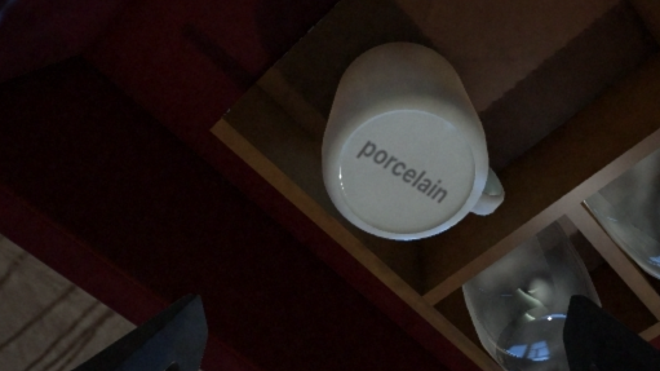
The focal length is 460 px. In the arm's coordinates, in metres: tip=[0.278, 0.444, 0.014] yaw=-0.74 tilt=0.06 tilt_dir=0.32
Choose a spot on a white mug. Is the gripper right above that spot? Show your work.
White mug: at (416, 140)
Going straight down, the gripper lands at: (384, 162)
Gap right in the picture ≈ 0.012 m
Gap up in the picture ≈ 0.010 m
Picture right, in the arm's axes = (cos(yaw), sin(yaw)) = (cos(-0.74), sin(-0.74)) = (0.738, -0.674)
Picture up, in the arm's axes = (-sin(yaw), cos(yaw)) = (0.674, 0.738)
Move = gap right * picture right + gap up * picture up = 0.012 * (0.738, -0.674) + 0.010 * (0.674, 0.738) = (0.016, -0.001) m
Target = tip + move = (0.278, 0.444) + (0.016, -0.001) = (0.294, 0.443) m
Length of the move = sqrt(0.016^2 + (-0.001)^2) = 0.016 m
Lined up (within 0.02 m)? 0.016 < 0.02, so yes
